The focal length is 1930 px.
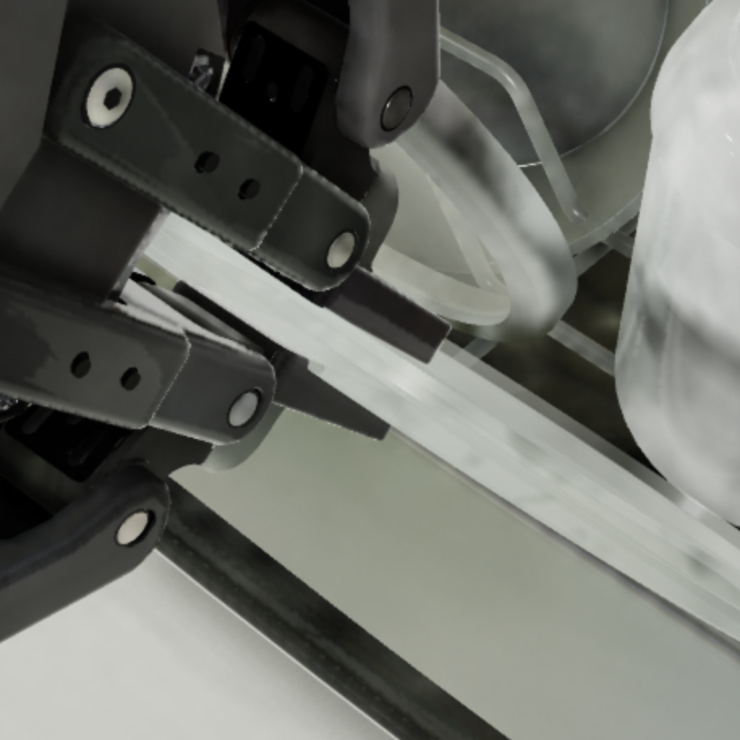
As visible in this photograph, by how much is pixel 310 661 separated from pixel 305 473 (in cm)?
8.7

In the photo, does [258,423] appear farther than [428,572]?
No

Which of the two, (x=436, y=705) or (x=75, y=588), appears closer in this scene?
(x=75, y=588)

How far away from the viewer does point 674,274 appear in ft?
1.13

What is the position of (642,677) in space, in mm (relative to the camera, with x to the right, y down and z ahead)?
(42, 47, 297)

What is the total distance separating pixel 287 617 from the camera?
42.3 centimetres

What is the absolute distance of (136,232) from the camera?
200 mm

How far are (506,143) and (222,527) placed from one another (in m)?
0.11

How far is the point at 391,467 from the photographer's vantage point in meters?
0.31

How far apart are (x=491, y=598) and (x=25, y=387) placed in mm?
141

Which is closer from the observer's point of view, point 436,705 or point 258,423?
point 258,423

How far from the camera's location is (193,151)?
19.1cm

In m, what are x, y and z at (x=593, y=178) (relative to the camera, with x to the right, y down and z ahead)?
(0.050, -0.043, 0.436)

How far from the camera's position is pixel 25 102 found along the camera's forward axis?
0.14 metres

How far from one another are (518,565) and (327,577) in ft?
0.20

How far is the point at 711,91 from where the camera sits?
32.7cm

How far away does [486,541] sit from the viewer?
1.002 feet
